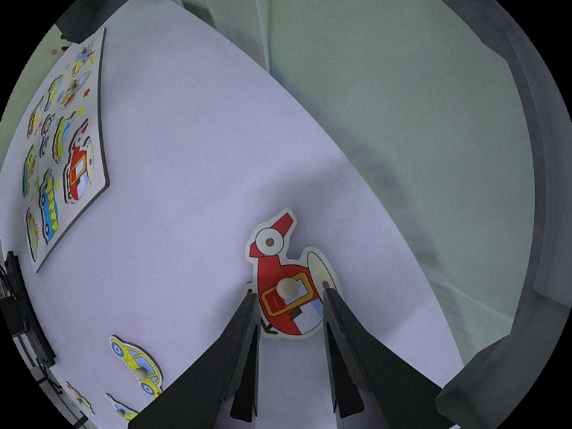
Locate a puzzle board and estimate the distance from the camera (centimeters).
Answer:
(69,156), 12.1 centimeters

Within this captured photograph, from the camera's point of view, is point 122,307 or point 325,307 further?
point 122,307

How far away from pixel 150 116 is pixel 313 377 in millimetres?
236

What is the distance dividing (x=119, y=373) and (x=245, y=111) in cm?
27.7

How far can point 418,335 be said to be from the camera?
121mm

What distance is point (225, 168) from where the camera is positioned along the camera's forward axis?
0.125 metres

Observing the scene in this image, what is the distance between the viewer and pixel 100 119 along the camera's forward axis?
12.4 cm

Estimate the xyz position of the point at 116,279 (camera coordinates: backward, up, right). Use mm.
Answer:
(-122, -53, -137)

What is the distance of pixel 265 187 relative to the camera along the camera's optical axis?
12.4 centimetres

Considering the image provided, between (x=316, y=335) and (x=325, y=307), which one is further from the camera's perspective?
(x=316, y=335)

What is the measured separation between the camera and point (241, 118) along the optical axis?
0.126 meters

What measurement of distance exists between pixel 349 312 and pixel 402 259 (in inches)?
2.91

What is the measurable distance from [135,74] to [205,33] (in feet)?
0.253

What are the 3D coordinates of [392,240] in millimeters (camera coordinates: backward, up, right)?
(-123, -17, 70)

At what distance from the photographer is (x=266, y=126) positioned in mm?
126

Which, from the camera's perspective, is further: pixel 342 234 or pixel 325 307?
pixel 342 234

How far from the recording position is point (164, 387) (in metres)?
0.119

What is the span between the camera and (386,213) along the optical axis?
4.87 inches
